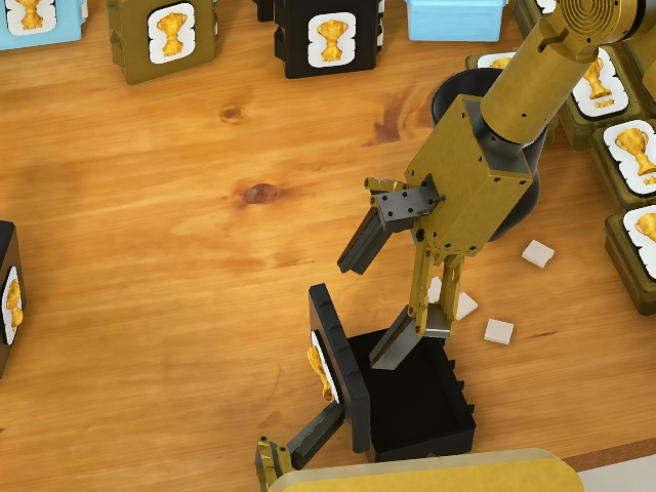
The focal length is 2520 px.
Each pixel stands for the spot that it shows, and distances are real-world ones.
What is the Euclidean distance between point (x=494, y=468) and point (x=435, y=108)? Approximately 1.02 metres
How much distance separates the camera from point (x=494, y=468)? Approximately 1.23 metres
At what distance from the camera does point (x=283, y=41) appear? Approximately 2.36 metres
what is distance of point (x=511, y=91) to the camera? Approximately 1.85 metres
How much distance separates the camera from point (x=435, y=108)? Approximately 2.22 metres
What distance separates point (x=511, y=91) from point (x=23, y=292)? Approximately 0.57 metres
